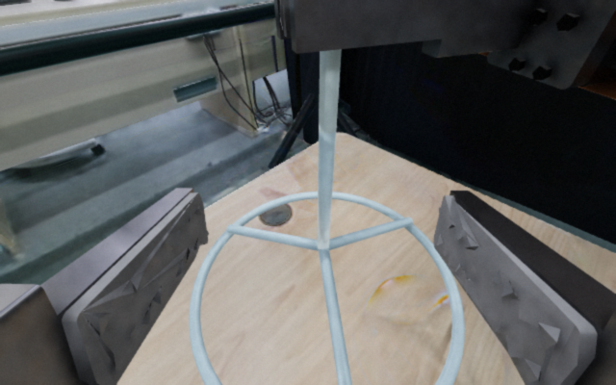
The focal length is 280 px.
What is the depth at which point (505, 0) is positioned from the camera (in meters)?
0.071

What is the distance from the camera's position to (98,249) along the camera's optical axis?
0.046 metres

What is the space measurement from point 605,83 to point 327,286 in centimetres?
11.4

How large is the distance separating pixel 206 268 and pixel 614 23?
0.575ft

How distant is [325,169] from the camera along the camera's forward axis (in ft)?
0.342

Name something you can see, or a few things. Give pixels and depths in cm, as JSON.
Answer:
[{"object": "white wire hook stand", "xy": [331, 103], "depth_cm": 8.7}]

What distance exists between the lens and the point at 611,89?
0.074 meters

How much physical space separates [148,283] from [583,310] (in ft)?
0.209

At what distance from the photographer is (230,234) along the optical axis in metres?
0.172

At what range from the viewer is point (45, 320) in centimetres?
3.2

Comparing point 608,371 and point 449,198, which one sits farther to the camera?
point 449,198

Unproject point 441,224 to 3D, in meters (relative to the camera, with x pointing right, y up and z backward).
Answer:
(0.032, -0.008, -0.067)

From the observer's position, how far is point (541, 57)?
0.249ft

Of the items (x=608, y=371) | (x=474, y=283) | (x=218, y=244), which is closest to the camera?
(x=608, y=371)

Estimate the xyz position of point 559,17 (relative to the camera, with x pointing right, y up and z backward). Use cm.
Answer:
(6.4, 4.4, -7.0)

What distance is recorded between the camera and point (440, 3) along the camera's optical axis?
6.8cm

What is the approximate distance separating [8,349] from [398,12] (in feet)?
0.292
